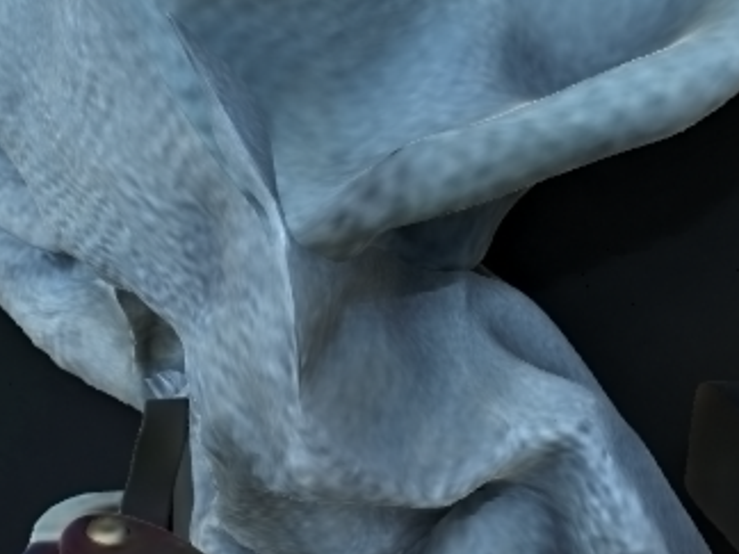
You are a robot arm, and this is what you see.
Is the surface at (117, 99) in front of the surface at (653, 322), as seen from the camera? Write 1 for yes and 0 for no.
1
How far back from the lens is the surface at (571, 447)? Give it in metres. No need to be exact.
around 0.17 metres
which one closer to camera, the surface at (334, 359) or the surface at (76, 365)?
the surface at (334, 359)
